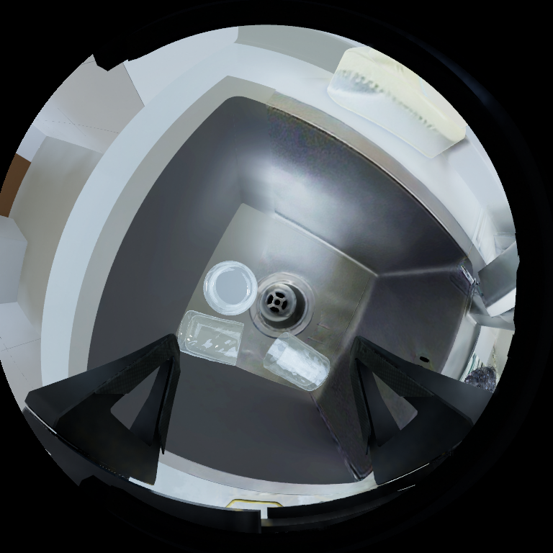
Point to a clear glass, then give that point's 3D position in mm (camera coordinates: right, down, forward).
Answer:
[308,366], at (48, 134, 272)

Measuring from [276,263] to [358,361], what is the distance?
10.02 inches

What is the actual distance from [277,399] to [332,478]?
0.156 m

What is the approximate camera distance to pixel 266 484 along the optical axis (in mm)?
117

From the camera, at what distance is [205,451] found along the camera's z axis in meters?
0.127

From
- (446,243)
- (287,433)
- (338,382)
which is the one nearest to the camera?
(446,243)

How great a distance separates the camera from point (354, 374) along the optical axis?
89 mm

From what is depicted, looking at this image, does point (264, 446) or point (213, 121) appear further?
point (264, 446)

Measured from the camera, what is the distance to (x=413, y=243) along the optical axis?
0.200m

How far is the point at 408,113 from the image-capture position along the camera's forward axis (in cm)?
10.6

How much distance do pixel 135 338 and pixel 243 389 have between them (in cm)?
17.3

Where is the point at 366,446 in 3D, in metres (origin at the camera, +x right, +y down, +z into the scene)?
(0.043, 0.081, 0.063)

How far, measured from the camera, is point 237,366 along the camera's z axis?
321 mm

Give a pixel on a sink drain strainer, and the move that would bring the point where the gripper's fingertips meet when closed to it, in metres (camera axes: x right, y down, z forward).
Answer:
(276, 308), offset (0.007, 0.029, 0.310)

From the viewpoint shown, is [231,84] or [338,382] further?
[338,382]

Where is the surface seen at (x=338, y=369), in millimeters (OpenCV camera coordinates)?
(109, 162, 311)

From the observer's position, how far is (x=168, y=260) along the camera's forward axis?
183mm

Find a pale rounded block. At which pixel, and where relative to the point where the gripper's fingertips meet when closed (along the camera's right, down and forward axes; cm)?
(363, 96), offset (8.2, -19.3, 1.3)

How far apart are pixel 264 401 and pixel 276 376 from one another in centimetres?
7.6

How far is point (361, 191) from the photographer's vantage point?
174 mm
